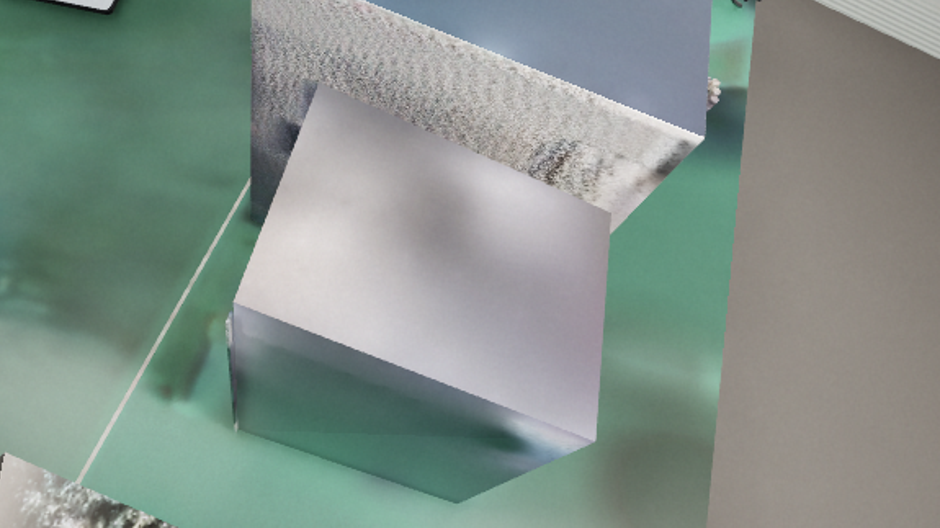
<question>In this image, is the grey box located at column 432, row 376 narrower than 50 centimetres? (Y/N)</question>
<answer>Y.</answer>
